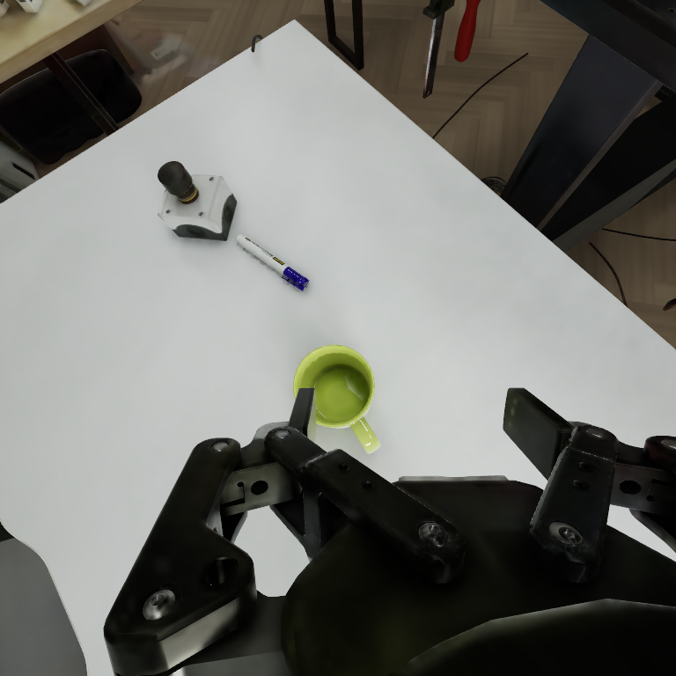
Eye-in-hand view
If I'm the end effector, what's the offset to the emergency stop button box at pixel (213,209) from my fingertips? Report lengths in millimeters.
208 mm to the left, 117 mm up and 345 mm forward, gripper frame.
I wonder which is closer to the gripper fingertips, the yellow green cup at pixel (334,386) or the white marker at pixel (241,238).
The yellow green cup, it's closer.
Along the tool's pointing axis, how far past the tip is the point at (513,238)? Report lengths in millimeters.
That'd be 355 mm.
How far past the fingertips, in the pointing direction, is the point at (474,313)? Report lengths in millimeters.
Close to 300 mm.
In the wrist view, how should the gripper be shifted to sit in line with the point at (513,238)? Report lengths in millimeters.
Adjust 213 mm to the right and 80 mm up.
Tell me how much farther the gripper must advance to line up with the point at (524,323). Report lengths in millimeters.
Roughly 288 mm.
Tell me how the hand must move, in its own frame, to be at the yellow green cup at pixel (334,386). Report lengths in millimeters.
The hand-frame displacement from the fingertips to the yellow green cup at pixel (334,386) is 39 mm to the left, 106 mm down and 253 mm forward.
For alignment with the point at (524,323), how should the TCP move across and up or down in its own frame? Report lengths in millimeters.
The sideways and vertical offset from the gripper's axis to the point at (524,323) is 210 mm to the right and 30 mm down.
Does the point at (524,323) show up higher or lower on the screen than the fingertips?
The point at (524,323) is higher in the camera image.
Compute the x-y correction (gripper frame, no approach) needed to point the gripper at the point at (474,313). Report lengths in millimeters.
The in-plane displacement from the gripper axis to the point at (474,313) amounts to 148 mm to the right and 19 mm down.
